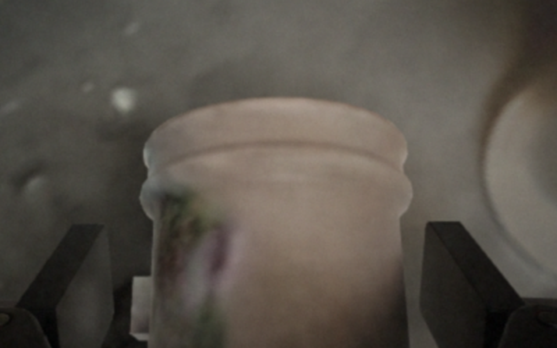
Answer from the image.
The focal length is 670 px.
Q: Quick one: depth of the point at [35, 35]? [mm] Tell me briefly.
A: Estimated at 187 mm.
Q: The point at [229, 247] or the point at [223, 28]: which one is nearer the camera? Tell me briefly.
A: Closer: the point at [229, 247]
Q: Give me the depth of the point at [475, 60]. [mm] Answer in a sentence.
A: The camera is 189 mm from the point at [475, 60].
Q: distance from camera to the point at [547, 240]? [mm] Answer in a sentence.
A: It's about 172 mm away.
